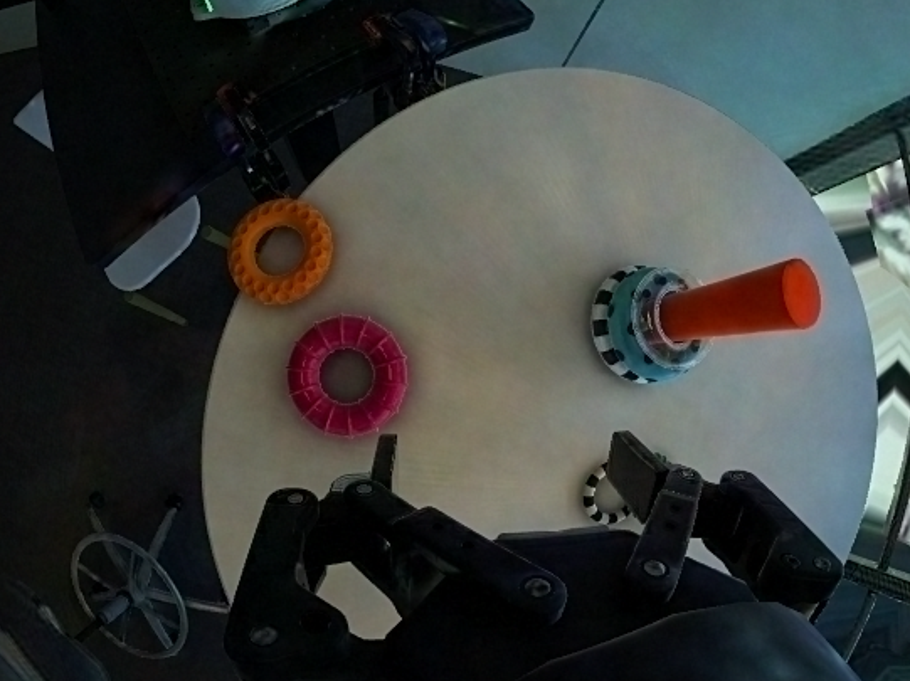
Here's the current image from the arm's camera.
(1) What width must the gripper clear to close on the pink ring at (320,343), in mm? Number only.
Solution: 91
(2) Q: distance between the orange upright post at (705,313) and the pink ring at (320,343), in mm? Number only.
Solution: 274
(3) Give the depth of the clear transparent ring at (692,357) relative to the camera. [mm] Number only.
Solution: 293
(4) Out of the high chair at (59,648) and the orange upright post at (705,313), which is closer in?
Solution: orange upright post
